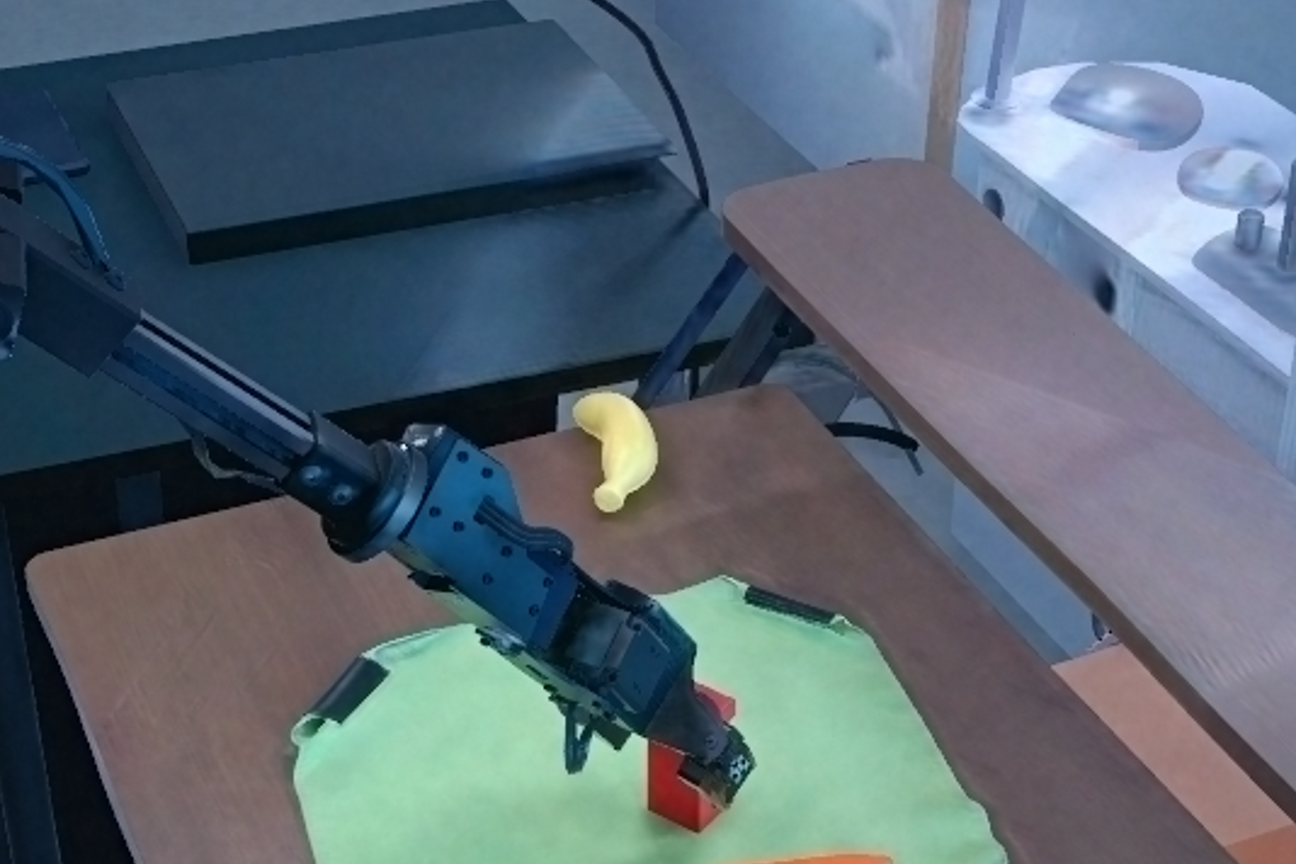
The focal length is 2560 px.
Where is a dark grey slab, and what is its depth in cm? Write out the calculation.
Pixel: (209, 178)
Edges: (141, 175), (632, 104)
Span in pixels = √((632 - 141)² + (175 - 104)²) = 496 px
Real span ≈ 36.8 cm
Depth = focal length · real span / span in pixels = 2560 · 36.8 / 496 = 189.9 cm
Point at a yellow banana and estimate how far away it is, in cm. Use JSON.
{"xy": [617, 435], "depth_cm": 137.4}
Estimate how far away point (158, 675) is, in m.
1.24
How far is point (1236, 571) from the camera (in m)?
1.09
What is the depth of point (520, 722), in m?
1.21
